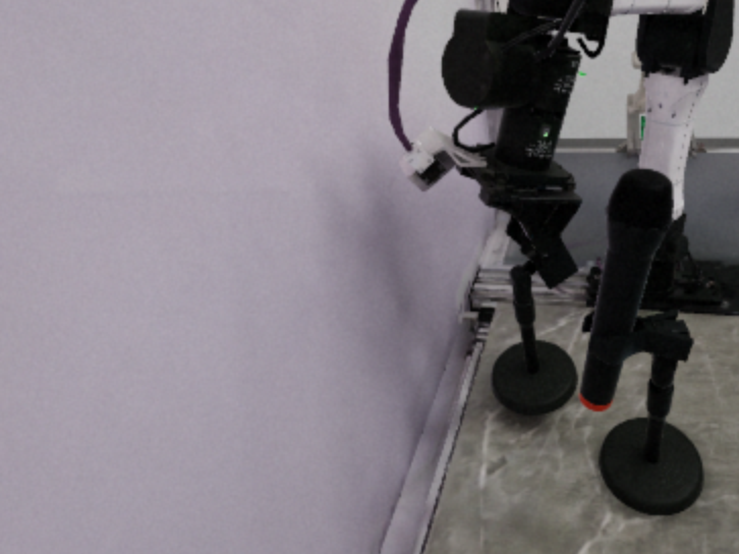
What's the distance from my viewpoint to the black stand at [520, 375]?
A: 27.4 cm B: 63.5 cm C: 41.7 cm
B
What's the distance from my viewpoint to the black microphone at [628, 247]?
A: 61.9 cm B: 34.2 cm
B
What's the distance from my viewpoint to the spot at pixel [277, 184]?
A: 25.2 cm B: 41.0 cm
B
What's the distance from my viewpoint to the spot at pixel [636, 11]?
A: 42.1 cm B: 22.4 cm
A
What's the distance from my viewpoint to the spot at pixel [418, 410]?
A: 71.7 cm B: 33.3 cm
A
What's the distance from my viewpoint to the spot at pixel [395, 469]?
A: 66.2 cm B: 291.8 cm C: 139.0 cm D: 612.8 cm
A
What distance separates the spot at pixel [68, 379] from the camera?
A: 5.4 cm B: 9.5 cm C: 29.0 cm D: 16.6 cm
C
